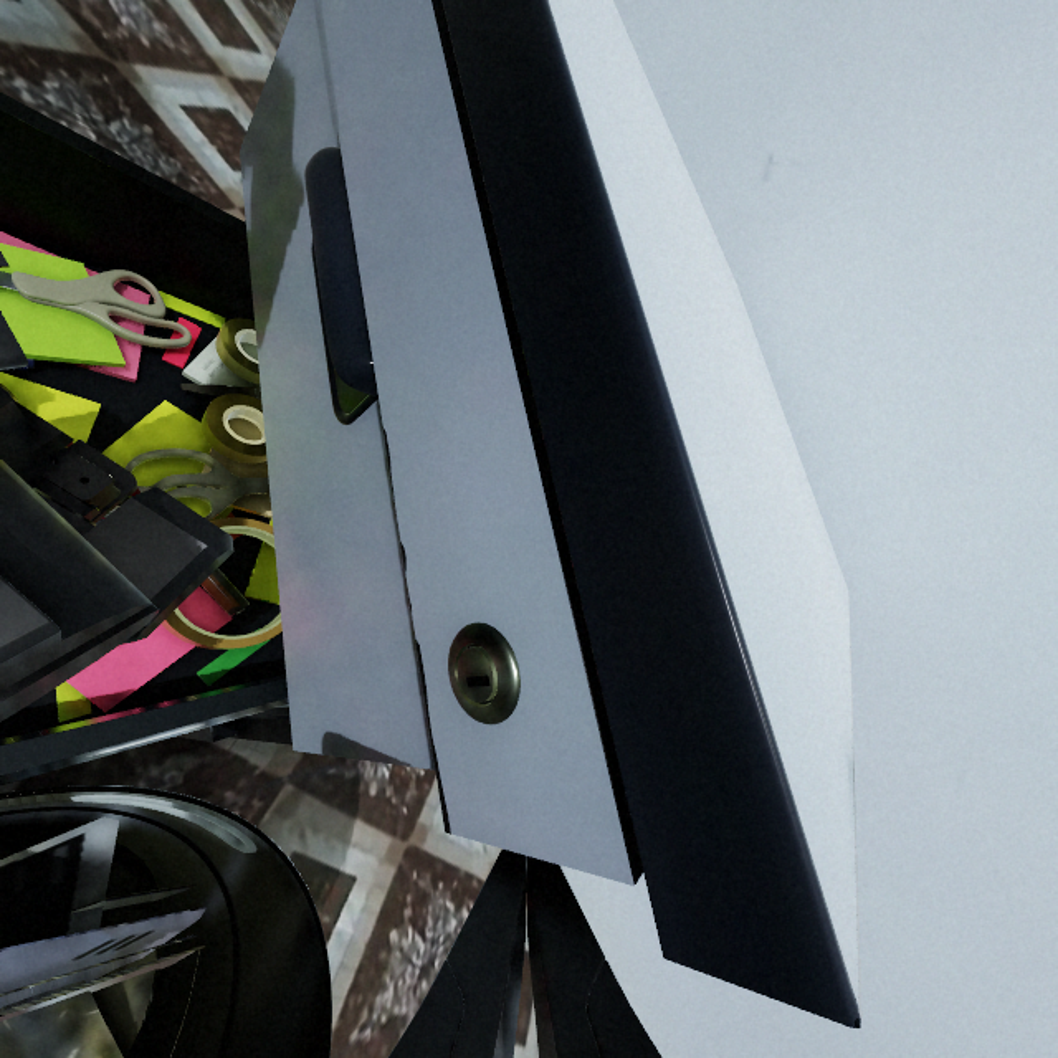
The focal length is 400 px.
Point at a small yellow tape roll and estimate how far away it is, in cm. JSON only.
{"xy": [243, 453], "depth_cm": 30.1}
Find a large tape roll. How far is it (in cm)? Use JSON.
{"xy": [189, 633], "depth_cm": 25.3}
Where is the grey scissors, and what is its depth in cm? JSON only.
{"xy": [71, 295], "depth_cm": 25.7}
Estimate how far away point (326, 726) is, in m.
0.178
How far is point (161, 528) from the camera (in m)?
0.170
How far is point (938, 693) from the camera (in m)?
0.394
